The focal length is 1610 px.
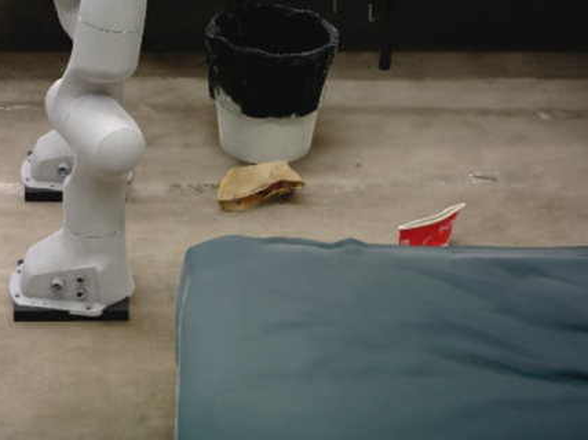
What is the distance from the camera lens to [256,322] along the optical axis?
233.8 centimetres

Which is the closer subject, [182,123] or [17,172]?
[17,172]

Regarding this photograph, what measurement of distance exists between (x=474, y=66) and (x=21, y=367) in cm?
158.5

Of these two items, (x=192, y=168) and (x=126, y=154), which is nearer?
(x=126, y=154)

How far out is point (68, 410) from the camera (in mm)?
2653

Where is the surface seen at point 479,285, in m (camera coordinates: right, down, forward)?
(0.282, 0.099, 2.445)

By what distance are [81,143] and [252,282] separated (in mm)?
452

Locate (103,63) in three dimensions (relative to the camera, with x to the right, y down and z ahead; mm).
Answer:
(-314, -258, 2660)

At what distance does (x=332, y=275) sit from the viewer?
246.1 centimetres

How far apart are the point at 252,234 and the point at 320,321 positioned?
0.83 metres

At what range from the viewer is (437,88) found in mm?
3775

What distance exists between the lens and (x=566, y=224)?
326.9 centimetres

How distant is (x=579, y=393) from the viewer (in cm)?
223.7

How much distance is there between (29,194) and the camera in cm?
320.8

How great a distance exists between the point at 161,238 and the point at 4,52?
903mm

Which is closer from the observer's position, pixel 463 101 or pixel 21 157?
pixel 21 157

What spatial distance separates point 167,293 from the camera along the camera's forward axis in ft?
9.73
